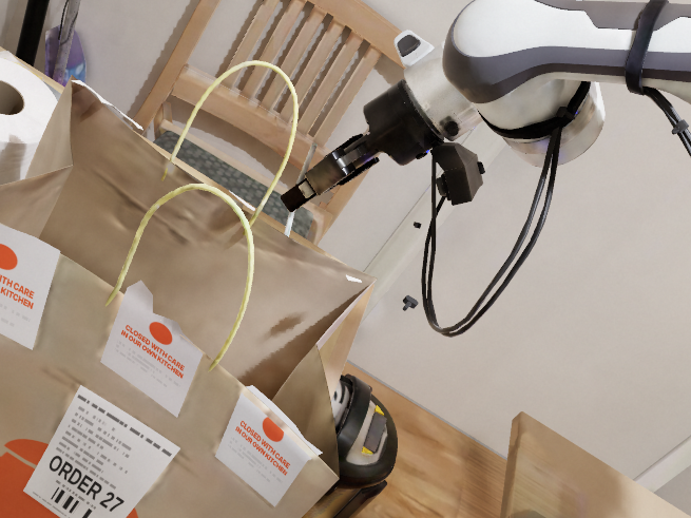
Query: What's the 3D distance point 352,337 to point 345,92 in meters?
Result: 0.78 metres.
Query: What's the 3D distance point 658,291 to point 72,20 in meters?
Result: 1.41 metres.
Query: What's the 3D distance point 479,250 to point 667,130 in meters?
Result: 0.50 metres.
